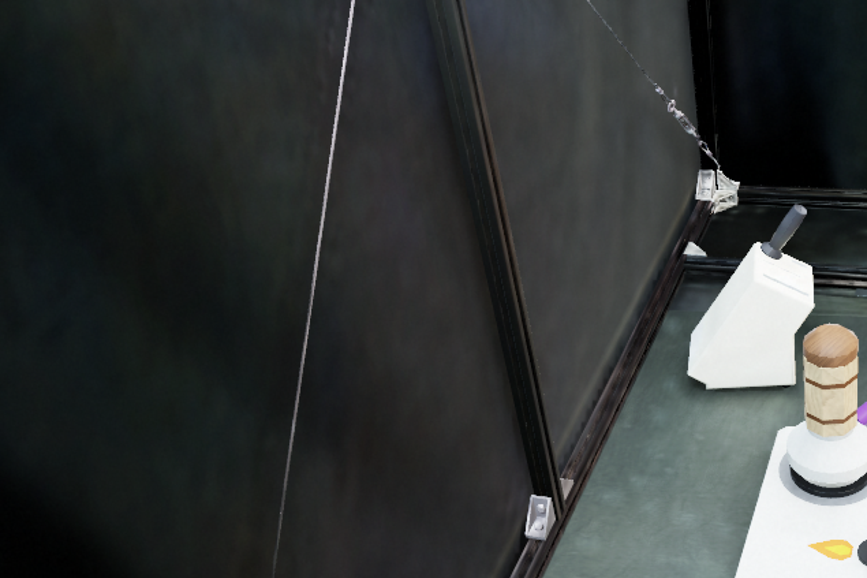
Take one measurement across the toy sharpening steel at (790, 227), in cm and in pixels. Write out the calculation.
True size ≈ 5.8 cm
Edges: (767, 256), (805, 210)
Size in pixels = √((805 − 767)² + (256 − 210)²) = 60 px
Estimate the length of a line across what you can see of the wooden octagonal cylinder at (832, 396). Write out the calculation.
True size ≈ 4.3 cm
Edges: (804, 396), (857, 396)
Size in pixels = 857 − 804 = 53 px
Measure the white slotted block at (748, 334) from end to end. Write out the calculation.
True size ≈ 13.9 cm
Edges: (735, 387), (768, 257)
Size in pixels = √((768 − 735)² + (387 − 257)²) = 134 px
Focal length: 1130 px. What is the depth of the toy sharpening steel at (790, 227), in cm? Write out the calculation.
Depth = focal length × true size ÷ size in pixels = 1130 × 5.8 ÷ 60 = 109.2 cm
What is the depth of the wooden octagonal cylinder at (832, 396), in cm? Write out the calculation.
Depth = focal length × true size ÷ size in pixels = 1130 × 4.3 ÷ 53 = 91.7 cm
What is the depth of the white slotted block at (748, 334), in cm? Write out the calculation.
Depth = focal length × true size ÷ size in pixels = 1130 × 13.9 ÷ 134 = 117.2 cm
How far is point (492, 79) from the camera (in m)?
0.871
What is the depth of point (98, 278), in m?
0.515
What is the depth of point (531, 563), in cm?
99.6
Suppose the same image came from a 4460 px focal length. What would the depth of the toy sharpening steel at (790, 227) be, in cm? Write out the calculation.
Depth = focal length × true size ÷ size in pixels = 4460 × 5.8 ÷ 60 = 431.1 cm
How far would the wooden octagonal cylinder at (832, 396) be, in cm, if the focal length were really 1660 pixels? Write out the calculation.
Depth = focal length × true size ÷ size in pixels = 1660 × 4.3 ÷ 53 = 134.7 cm
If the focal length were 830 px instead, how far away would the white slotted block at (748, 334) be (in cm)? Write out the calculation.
Depth = focal length × true size ÷ size in pixels = 830 × 13.9 ÷ 134 = 86.1 cm
